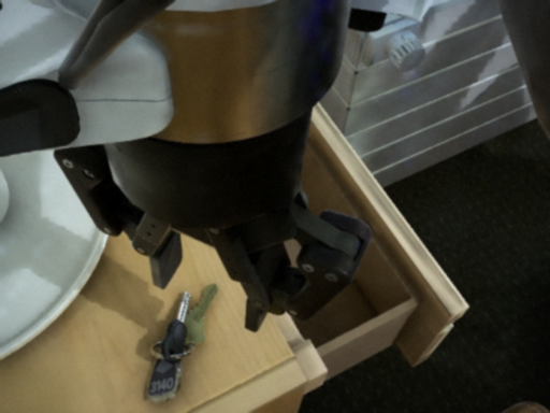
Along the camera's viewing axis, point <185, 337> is 41.3 centimeters out.
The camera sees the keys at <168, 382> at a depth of 39.8 centimeters.
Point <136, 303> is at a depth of 43.9 centimeters.
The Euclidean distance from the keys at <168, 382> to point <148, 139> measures 25.2 centimeters.
